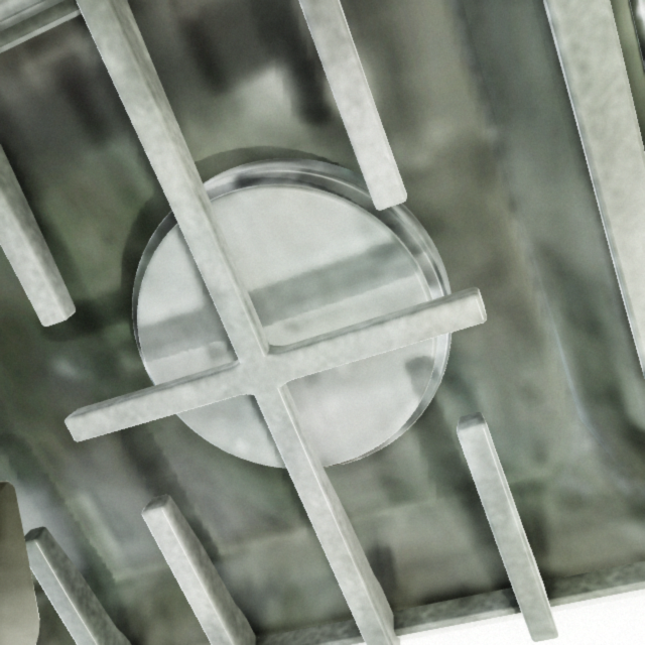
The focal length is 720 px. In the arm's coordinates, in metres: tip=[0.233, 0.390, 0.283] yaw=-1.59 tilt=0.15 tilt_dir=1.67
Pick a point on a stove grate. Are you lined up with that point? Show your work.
Stove grate: at (275, 365)
Where the gripper would land: (419, 189)
Offset right in the picture ≈ -0.042 m
Offset up in the picture ≈ -0.048 m
Picture right, in the arm's axes = (cos(yaw), sin(yaw)) = (cos(-1.59), sin(-1.59)) = (-0.019, -1.000)
Picture up, in the arm's axes = (-sin(yaw), cos(yaw)) = (1.000, -0.019)
Move = offset right × picture right + offset up × picture up = -0.042 × (-0.019, -1.000) + (-0.048) × (1.000, -0.019) = (-0.047, 0.043) m
New position = tip + move = (0.233, 0.390) + (-0.047, 0.043) = (0.186, 0.433) m
Distance to move = √((-0.047)² + 0.043²) = 0.064 m
Lined up (within 0.02 m)? 0.064 ≥ 0.02, so no
